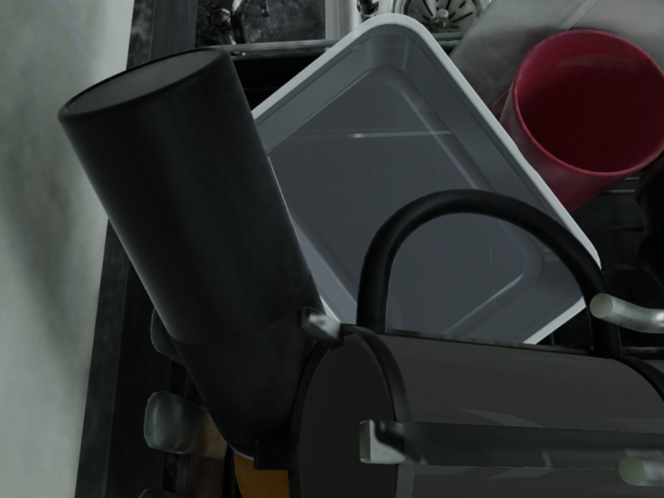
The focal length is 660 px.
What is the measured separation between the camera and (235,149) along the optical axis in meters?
0.25

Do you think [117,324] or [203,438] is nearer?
[203,438]

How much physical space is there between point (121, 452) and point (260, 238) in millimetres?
188

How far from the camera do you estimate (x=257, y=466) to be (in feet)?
0.96

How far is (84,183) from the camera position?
1.255ft

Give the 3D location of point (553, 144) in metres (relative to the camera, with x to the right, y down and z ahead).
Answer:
(0.142, -0.067, 0.425)

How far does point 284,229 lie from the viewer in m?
0.28

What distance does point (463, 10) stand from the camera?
0.79 m

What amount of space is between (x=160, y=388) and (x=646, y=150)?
337 mm

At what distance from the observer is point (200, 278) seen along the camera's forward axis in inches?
10.41

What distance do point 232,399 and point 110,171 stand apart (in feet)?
0.39

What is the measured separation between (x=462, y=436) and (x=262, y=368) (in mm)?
99

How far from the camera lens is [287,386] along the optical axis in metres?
0.30

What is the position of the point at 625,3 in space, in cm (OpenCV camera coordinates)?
(14.1, -11.8, 31.8)

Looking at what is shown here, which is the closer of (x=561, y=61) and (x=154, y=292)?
(x=154, y=292)

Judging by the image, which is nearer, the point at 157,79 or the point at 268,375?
the point at 157,79

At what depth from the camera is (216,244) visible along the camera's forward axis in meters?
0.26
